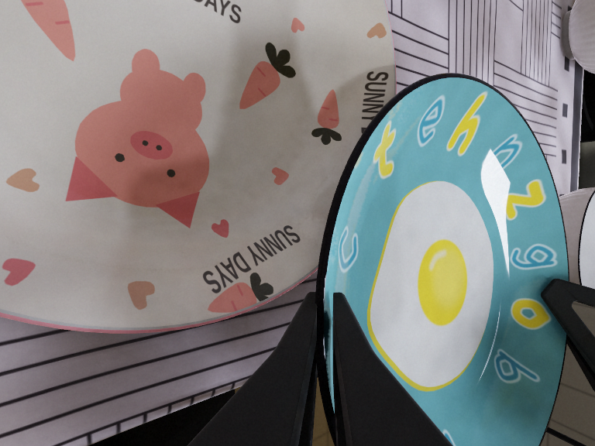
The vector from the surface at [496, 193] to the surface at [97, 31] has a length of 21 cm.
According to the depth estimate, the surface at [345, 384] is 6 cm from the camera.
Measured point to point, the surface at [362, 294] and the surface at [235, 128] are 9 cm apart.
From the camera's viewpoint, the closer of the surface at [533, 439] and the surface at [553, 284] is the surface at [533, 439].
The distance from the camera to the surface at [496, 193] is 19 cm.
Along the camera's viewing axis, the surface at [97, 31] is 12 cm out.
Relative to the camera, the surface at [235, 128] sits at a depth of 15 cm.
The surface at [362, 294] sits 14 cm from the camera.
